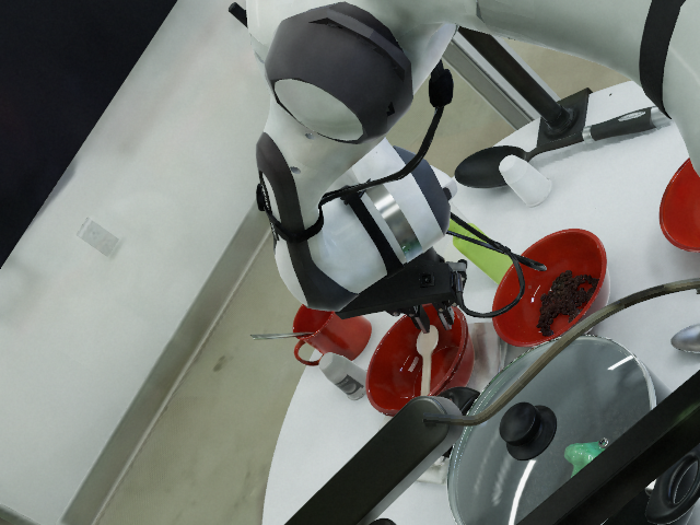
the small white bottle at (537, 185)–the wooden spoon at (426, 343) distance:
0.26 metres
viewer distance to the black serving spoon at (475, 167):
1.72 metres
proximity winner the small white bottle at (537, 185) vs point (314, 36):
point (314, 36)
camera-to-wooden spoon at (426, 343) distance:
1.55 metres
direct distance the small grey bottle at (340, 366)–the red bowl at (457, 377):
0.22 metres
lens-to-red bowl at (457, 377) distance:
1.45 metres
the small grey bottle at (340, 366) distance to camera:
1.62 metres
